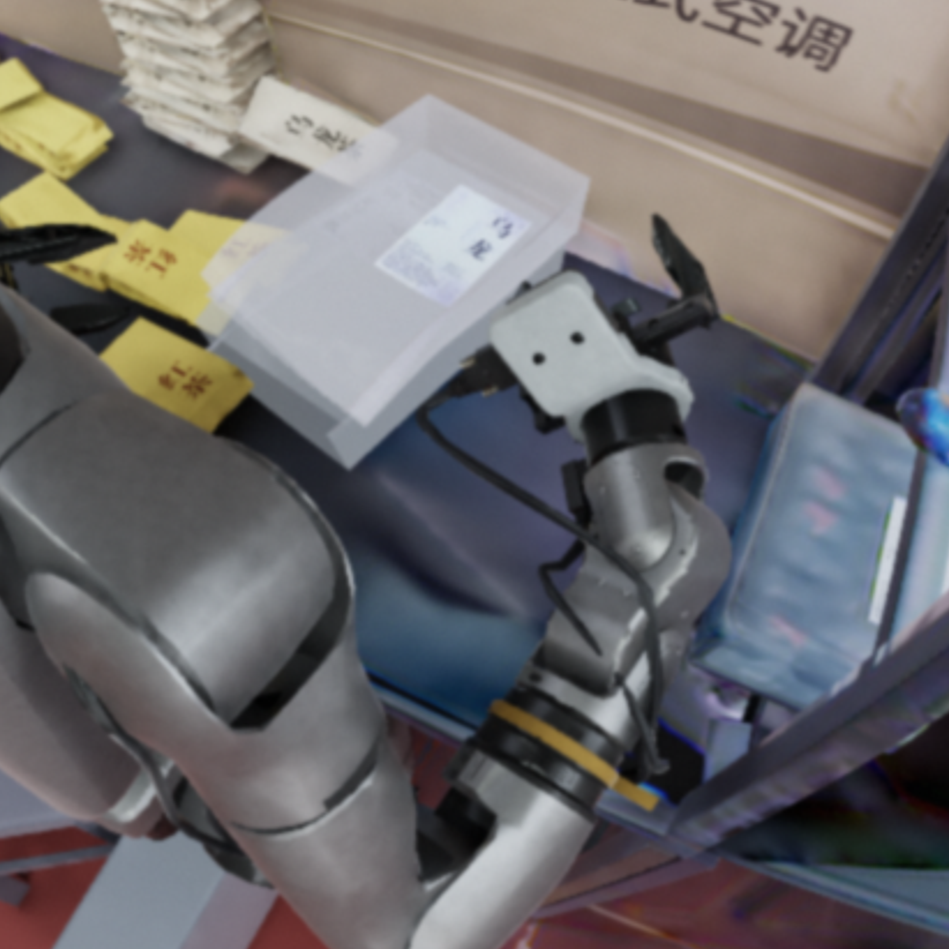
> What is the width of the clear plastic box @ <317, 287>?
153 millimeters
> Let me know the depth of the clear plastic box @ <317, 287>.
545 millimeters
